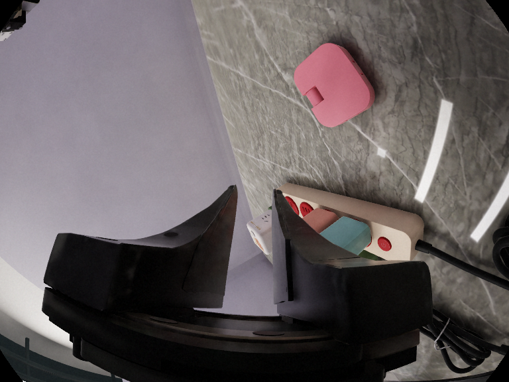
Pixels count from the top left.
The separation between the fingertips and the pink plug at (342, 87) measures eleven centimetres.
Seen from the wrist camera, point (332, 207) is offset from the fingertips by nine centimetres to the right.
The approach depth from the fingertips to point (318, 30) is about thirteen centimetres.
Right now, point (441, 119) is fourteen centimetres from the gripper tips.
